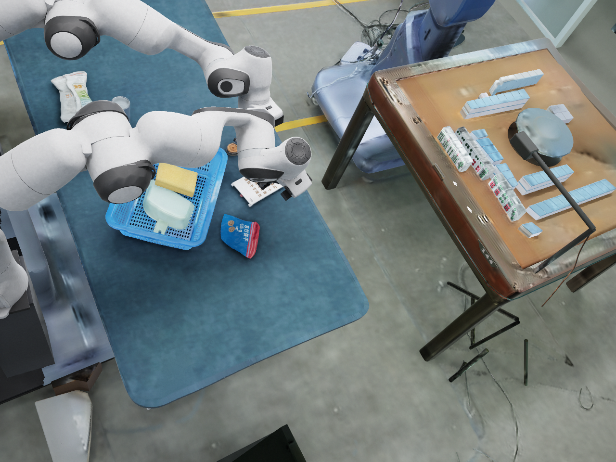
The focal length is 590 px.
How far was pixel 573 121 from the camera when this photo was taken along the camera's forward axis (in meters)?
2.36

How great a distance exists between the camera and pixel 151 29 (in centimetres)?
140.8

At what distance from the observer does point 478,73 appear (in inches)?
93.41

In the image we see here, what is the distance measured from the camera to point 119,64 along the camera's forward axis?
194.4cm

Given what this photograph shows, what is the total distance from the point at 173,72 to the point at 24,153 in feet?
3.19

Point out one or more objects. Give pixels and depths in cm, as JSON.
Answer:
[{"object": "light green dustpan", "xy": [175, 204], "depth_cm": 169.3}, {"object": "yellow block", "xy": [170, 181], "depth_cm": 170.8}, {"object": "blue basket", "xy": [204, 215], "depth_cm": 165.5}]

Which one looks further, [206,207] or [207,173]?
[207,173]

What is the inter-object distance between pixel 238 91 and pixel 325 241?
51.6 centimetres

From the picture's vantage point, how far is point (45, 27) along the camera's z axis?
4.379ft

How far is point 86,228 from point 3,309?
297mm

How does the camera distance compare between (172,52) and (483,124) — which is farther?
(483,124)

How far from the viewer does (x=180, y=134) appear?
1.19 m

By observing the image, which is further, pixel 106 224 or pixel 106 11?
pixel 106 224

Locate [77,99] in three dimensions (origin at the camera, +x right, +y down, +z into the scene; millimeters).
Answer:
(-698, -399, 1783)

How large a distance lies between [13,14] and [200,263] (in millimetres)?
755

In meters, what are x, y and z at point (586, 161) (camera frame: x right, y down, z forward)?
(1.068, -0.265, 2.259)

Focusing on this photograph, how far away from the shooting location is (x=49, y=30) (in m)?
1.32

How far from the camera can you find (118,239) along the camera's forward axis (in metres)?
1.62
